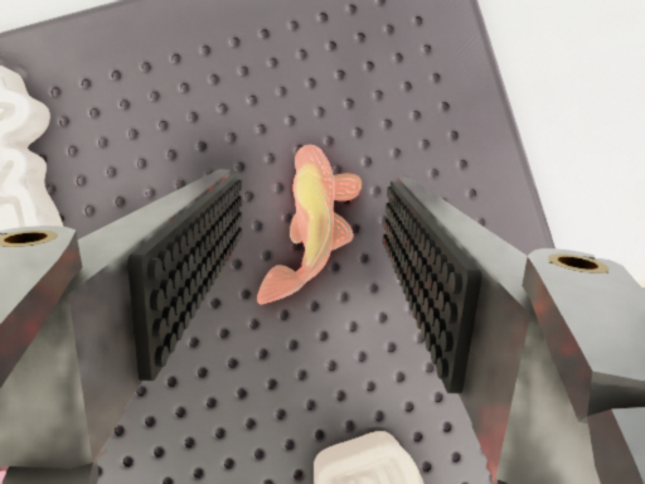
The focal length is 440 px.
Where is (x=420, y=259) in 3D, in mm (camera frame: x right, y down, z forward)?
(19, 3, 83)

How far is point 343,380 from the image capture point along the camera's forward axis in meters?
0.182

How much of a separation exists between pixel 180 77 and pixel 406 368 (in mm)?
155

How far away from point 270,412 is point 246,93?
0.134m

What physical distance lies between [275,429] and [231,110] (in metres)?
0.134

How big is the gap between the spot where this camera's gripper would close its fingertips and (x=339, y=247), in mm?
54

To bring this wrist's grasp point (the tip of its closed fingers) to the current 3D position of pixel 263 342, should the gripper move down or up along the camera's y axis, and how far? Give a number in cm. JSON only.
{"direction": "down", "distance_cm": 5.1}

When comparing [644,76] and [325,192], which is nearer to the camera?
[325,192]

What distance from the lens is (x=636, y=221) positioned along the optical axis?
191 millimetres

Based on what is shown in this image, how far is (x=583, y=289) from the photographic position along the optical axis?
41 mm

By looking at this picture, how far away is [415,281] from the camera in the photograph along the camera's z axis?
3.43 inches

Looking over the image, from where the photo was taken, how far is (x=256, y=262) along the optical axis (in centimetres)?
18.3

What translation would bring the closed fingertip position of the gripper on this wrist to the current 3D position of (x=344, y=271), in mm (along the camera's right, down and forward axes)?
(12, 22, 52)

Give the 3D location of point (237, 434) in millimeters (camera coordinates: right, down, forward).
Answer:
(-35, 79, 180)

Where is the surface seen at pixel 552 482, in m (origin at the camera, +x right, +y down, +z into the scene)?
(0.027, 0.028, 0.052)

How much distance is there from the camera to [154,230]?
2.72 inches

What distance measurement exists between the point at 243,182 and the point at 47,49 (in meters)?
0.099

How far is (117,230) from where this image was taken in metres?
0.068

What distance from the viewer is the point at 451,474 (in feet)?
0.597

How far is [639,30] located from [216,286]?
21.7 cm

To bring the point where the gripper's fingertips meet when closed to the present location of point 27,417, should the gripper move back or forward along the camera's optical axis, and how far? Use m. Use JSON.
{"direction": "back", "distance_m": 0.083}

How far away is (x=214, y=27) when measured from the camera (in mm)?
185

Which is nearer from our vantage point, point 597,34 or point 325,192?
point 325,192

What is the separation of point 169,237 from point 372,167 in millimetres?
128
